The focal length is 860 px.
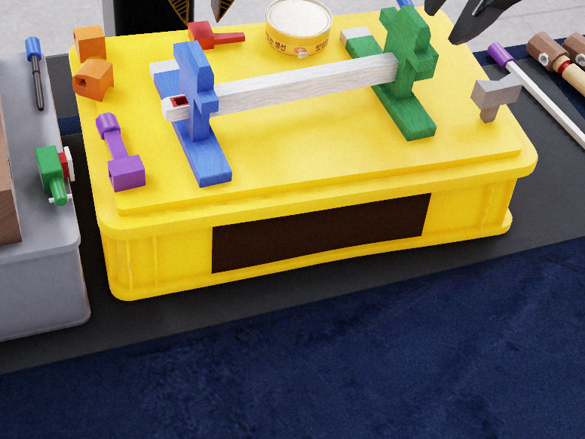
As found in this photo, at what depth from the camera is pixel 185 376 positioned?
2.640 feet

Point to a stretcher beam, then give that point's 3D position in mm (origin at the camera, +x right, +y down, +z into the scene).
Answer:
(270, 87), at (-21, -127, 821)

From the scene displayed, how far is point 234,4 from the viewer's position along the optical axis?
247.4 centimetres

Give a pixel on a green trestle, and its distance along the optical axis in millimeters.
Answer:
[415,44], 823 millimeters

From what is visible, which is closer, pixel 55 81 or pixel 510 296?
pixel 510 296

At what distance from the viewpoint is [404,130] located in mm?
868

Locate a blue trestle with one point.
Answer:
(188, 72)

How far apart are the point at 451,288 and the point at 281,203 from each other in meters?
0.216

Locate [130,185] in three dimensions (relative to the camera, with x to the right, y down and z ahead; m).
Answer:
(-0.149, -0.031, 0.785)

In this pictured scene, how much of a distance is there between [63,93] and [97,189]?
40.97 inches

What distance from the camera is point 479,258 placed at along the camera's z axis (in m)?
0.929

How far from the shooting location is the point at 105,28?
168.8 centimetres

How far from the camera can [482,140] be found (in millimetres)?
881

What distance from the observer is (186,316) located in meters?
0.845

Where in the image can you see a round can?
[298, 18]

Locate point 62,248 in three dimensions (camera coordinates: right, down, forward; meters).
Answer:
(-0.198, 0.025, 0.739)

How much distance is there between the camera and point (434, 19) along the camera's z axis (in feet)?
3.324

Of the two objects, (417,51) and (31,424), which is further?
(417,51)

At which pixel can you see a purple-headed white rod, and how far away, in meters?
[499, 50], 1.147 meters

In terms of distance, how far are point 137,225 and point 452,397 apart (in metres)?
0.334

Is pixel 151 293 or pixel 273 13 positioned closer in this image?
pixel 151 293

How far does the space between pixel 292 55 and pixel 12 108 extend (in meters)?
0.302
